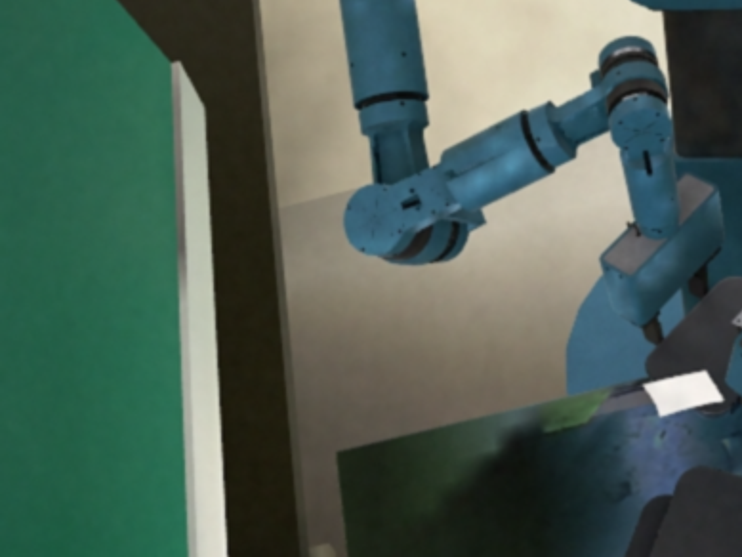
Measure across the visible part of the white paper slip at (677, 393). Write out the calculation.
Physical span ≈ 6.7 cm
Edges: (653, 400), (715, 384)
Span in pixels = √((715 − 653)² + (400 − 384)²) = 64 px
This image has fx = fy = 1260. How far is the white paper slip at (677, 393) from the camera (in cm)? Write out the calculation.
Depth = focal length × physical span / span in pixels = 1260 × 6.7 / 64 = 131.9 cm
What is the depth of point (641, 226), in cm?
124.6
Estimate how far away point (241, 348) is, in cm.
161.0
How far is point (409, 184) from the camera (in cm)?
126.9
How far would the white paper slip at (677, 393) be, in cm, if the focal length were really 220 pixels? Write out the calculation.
Depth = focal length × physical span / span in pixels = 220 × 6.7 / 64 = 23.0 cm
